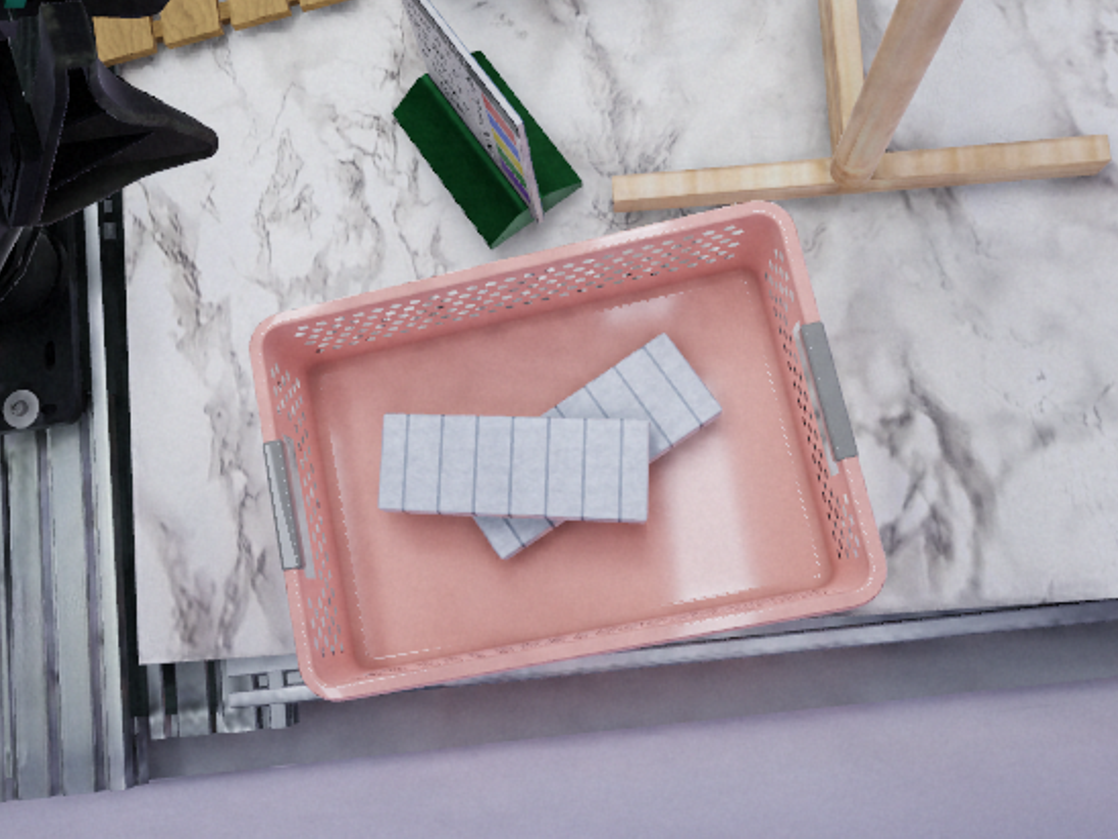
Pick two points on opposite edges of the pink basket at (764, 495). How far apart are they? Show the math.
Actual size ≈ 29.6 cm
Edge pixels: (271, 501), (842, 398)
Apparent size = sqrt((842 - 271)^2 + (501 - 398)^2) = 580 px
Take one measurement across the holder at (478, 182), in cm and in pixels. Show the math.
Actual size ≈ 11.4 cm
Edge pixels: (408, 90), (514, 234)
Apparent size = sqrt((514 - 408)^2 + (234 - 90)^2) = 179 px
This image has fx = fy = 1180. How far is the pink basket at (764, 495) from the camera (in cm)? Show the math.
Distance from the camera = focal length * actual size / apparent size = 1180 * 29.6 / 580 = 60.2 cm
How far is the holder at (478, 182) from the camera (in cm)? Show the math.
Distance from the camera = focal length * actual size / apparent size = 1180 * 11.4 / 179 = 75.2 cm
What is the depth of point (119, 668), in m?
0.722
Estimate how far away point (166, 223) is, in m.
0.769
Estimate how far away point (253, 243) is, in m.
0.753
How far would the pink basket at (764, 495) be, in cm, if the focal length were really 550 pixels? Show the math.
Distance from the camera = focal length * actual size / apparent size = 550 * 29.6 / 580 = 28.1 cm
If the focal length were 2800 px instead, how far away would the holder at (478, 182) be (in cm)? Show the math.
Distance from the camera = focal length * actual size / apparent size = 2800 * 11.4 / 179 = 178.3 cm
